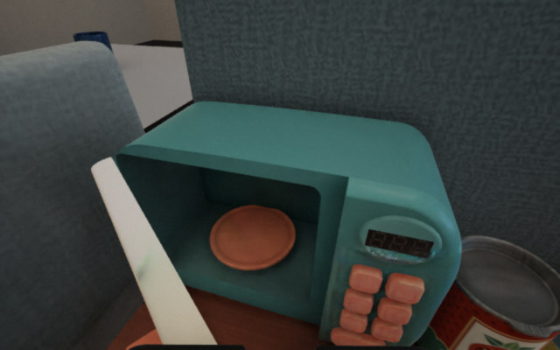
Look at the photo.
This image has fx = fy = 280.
### What's the distance to the orange plate at 266,238 from the camera position?
The orange plate at 266,238 sits about 25.9 centimeters away.

### Given the spot at pixel 507,37 and the spot at pixel 283,283, return the one closer to the camera.
The spot at pixel 507,37 is nearer the lens.

### Which one is closer up, the spot at pixel 429,265 or the spot at pixel 298,273?
The spot at pixel 429,265 sits closer.

### What distance is there between the spot at pixel 507,37 and the orange plate at 266,238?
22.7 centimeters

### Has the spot at pixel 363,321 got more than 10 centimeters of space between it and the camera? True or false?
true

### Camera distance of the spot at pixel 500,144?
That's 20.2 centimeters.

### depth of the spot at pixel 433,59
Depth: 18.5 centimeters.

